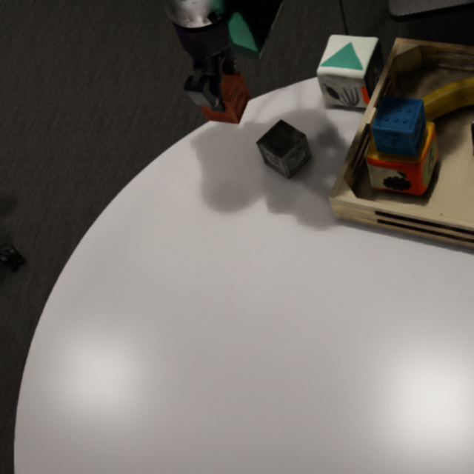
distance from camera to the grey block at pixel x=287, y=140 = 1.134 metres
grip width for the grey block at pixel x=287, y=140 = 0.076 metres
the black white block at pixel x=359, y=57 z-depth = 1.138 metres
